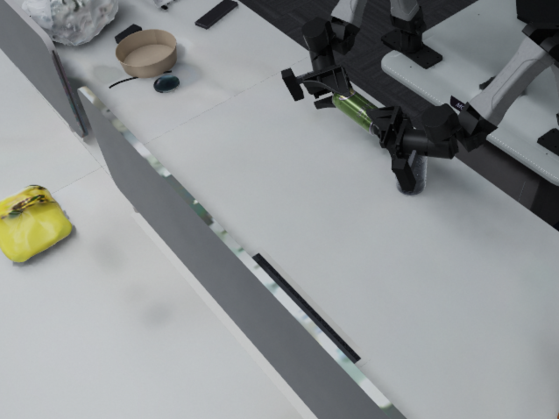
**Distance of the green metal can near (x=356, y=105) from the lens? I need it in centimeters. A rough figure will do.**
about 170cm

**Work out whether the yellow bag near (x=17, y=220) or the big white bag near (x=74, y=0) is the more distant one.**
the big white bag

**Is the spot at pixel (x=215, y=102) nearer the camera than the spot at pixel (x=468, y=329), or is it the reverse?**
the spot at pixel (x=468, y=329)

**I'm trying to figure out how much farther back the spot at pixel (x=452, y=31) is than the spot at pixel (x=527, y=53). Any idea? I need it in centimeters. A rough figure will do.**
about 72cm

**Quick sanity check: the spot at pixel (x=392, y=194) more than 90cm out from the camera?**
yes

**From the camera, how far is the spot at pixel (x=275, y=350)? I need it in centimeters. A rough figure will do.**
about 143cm

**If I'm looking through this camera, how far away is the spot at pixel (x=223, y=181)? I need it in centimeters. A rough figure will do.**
about 193cm

